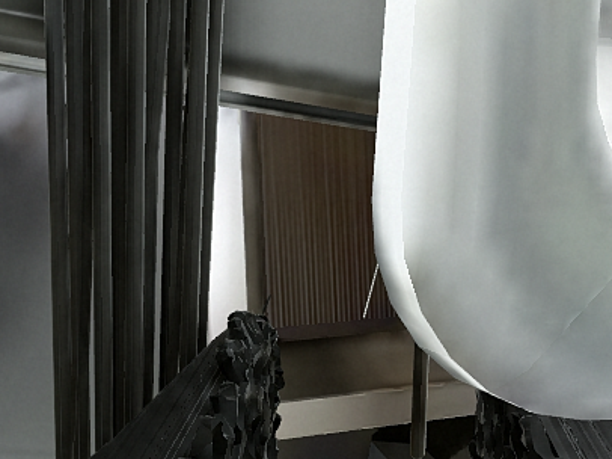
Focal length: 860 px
Is the gripper pointing at the surface at 64,123 tightly enough, meaning within 2.7 cm?
Options: Yes | No
Answer: No
Range to the surface at 64,123?
Options: 10 cm | 15 cm | 24 cm
Answer: 10 cm
